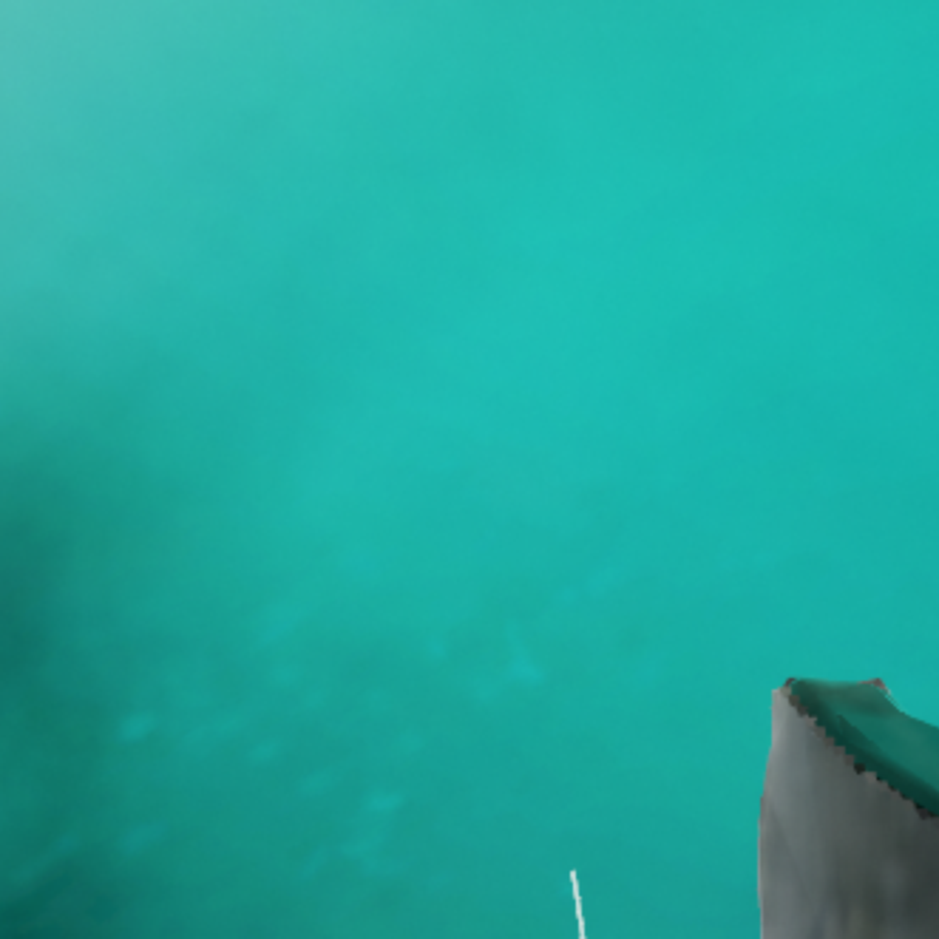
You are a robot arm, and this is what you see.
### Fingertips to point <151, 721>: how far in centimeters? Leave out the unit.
15.4

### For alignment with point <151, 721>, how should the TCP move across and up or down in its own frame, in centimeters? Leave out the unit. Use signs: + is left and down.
1.7, 8.5

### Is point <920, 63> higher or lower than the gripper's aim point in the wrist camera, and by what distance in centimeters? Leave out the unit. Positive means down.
-0.7

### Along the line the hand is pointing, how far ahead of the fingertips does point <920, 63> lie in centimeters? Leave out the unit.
12.8

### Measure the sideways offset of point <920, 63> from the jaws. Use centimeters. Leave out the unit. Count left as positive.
-7.6

